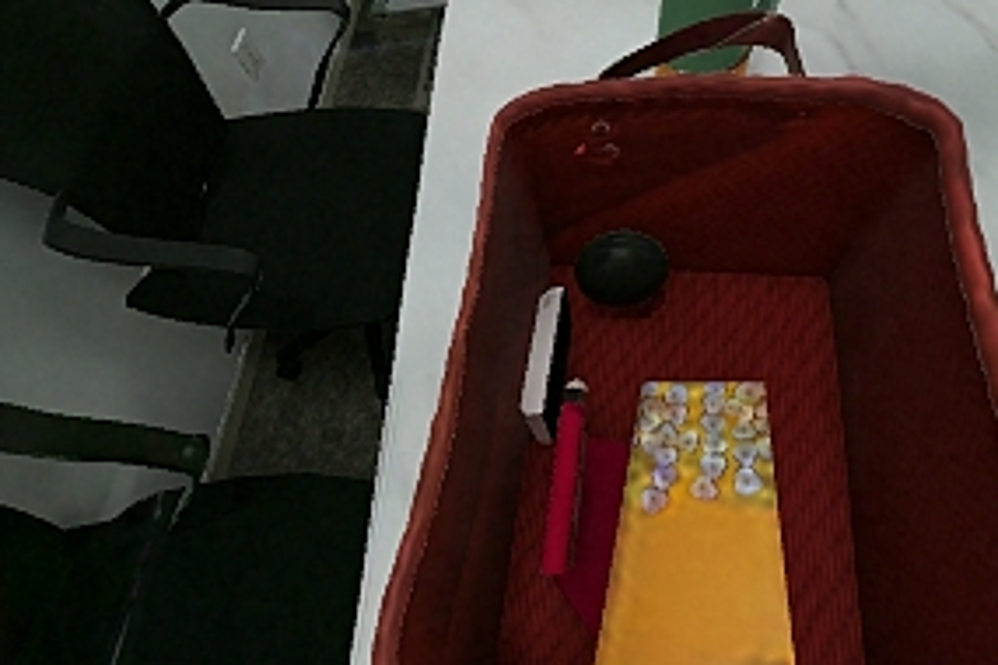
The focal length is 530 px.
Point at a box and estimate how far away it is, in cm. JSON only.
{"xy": [698, 498], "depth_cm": 24.7}
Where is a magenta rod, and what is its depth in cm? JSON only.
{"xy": [565, 502], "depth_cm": 31.8}
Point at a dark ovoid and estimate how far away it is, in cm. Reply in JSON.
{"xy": [614, 285], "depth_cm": 40.0}
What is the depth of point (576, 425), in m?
0.34
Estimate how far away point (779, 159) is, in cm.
35.3
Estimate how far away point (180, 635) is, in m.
0.67
